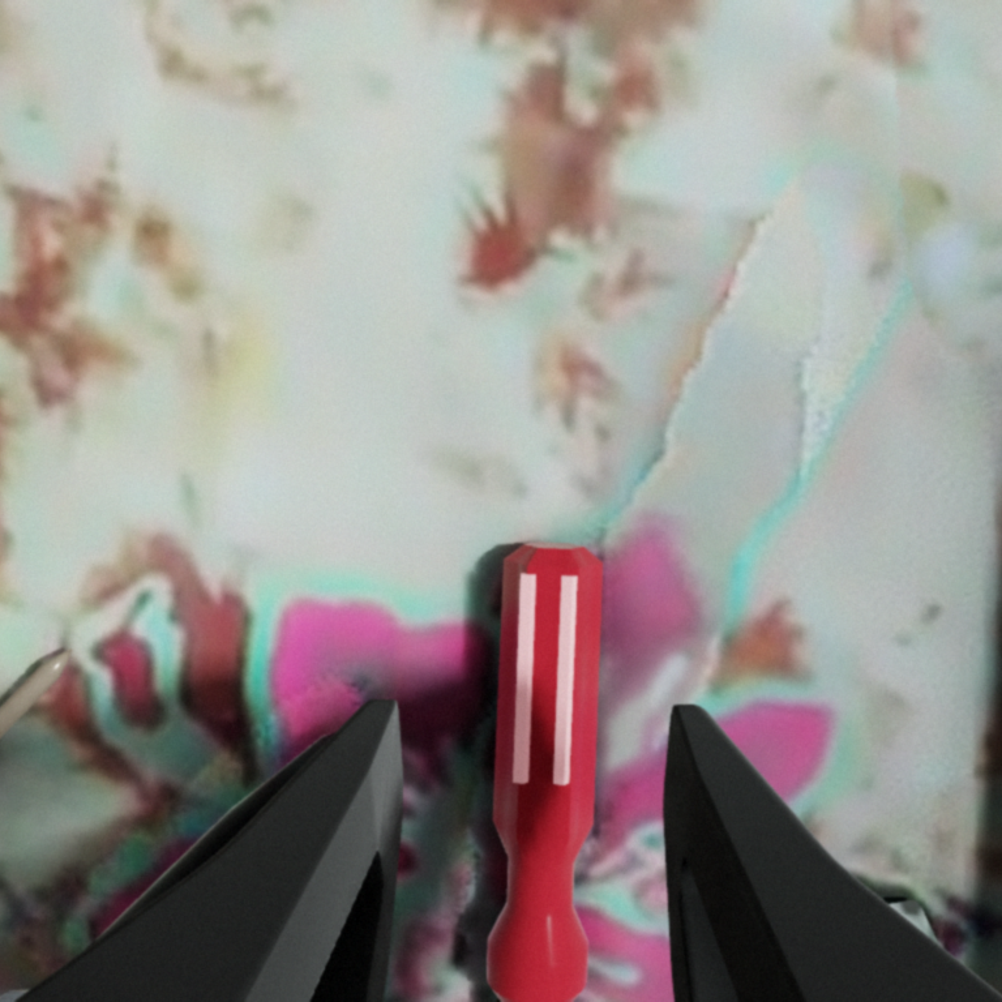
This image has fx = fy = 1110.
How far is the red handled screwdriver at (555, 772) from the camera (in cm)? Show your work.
Physical size: about 1.3 cm
Endpoints: (494, 770), (594, 774)
Apparent size = sqrt((594 - 494)^2 + (774 - 770)^2) = 100 px
Depth = focal length * physical size / apparent size = 1110 * 1.3 / 100 = 14.4 cm
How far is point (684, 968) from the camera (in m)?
0.10
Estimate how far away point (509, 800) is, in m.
0.14
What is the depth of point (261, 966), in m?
0.07
